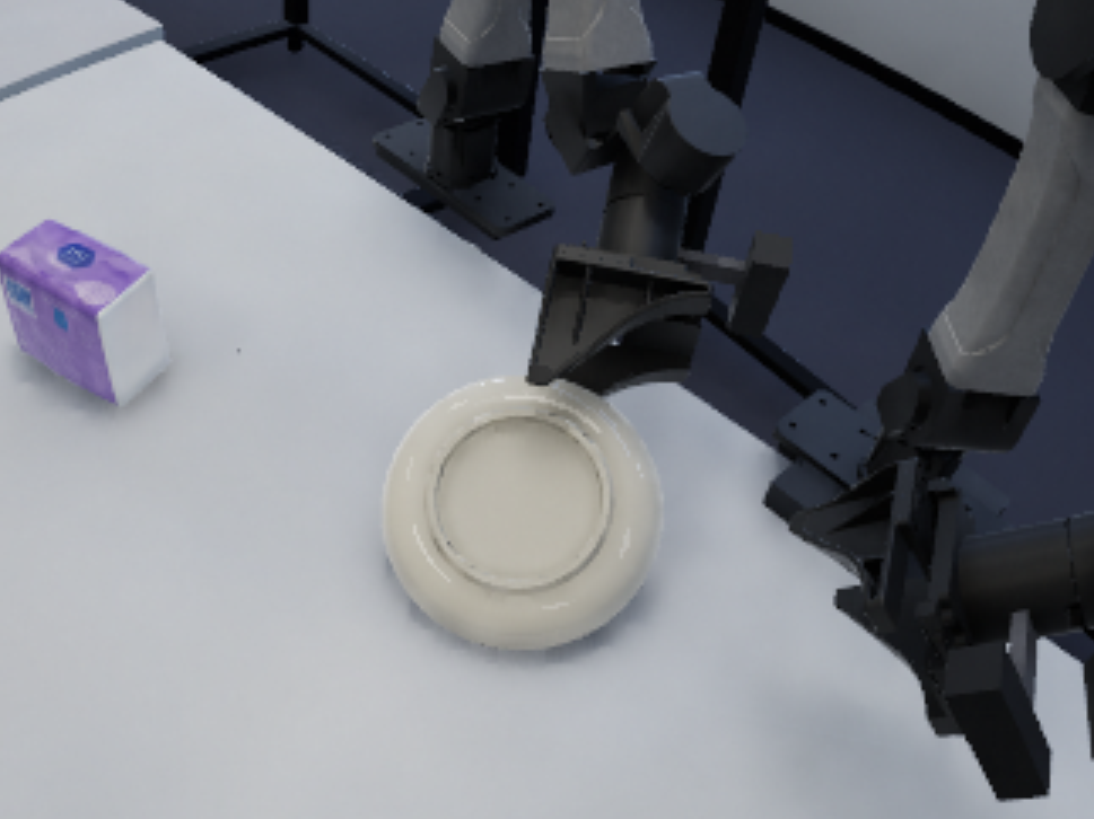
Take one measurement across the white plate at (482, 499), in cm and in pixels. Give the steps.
Actual size ~ 17.5 cm
Opposite edges: (383, 512), (663, 512)
Apparent size = 663 - 383 = 280 px
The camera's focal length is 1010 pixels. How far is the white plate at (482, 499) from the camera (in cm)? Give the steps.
Depth = focal length * actual size / apparent size = 1010 * 17.5 / 280 = 63.1 cm
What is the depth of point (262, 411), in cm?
71.3
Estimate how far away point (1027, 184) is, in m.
0.526
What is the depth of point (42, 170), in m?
0.874
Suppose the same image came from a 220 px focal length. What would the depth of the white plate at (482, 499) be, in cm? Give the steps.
Depth = focal length * actual size / apparent size = 220 * 17.5 / 280 = 13.8 cm
